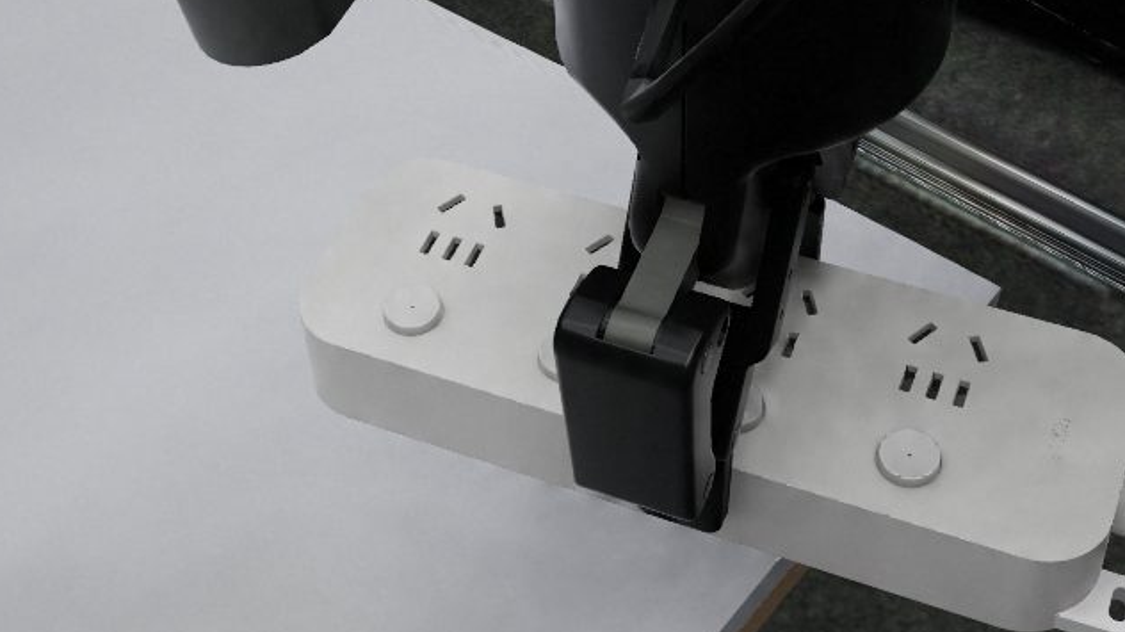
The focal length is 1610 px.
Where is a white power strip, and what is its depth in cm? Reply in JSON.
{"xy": [988, 522], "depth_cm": 35.5}
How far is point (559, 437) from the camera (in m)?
0.386
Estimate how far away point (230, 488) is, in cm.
56.9
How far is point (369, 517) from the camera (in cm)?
56.0
